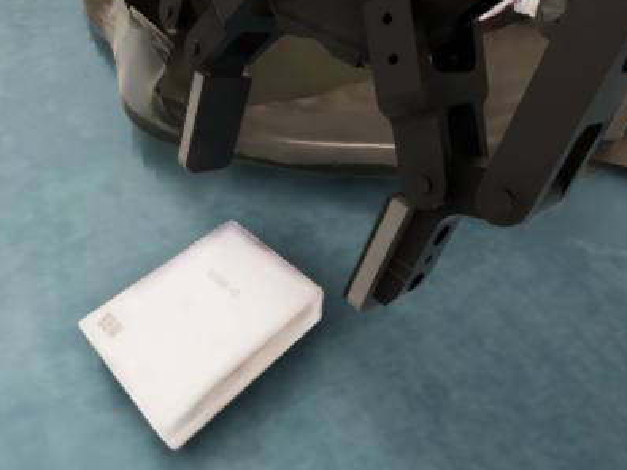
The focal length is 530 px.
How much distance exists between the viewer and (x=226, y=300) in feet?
0.631

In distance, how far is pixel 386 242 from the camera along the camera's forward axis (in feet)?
0.477

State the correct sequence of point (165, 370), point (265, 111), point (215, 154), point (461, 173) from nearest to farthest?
1. point (461, 173)
2. point (165, 370)
3. point (215, 154)
4. point (265, 111)

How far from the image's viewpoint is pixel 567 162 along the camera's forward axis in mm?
132

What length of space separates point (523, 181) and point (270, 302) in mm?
101

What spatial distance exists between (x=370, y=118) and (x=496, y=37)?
0.352 ft

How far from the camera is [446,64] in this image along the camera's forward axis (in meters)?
0.149

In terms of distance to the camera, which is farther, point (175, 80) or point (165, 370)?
point (175, 80)

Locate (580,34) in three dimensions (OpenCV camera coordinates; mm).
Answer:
(49, -37, 107)

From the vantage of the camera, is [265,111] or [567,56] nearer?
[567,56]

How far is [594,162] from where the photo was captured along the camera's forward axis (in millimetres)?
274

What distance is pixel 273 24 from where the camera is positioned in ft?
0.569

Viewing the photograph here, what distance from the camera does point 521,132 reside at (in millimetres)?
117

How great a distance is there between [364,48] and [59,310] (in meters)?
0.173

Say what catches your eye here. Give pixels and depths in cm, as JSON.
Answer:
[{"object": "small white box", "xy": [164, 323], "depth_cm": 18.5}]

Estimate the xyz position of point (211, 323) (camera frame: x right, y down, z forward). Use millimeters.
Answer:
(-37, 32, 186)

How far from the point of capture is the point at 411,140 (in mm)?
133
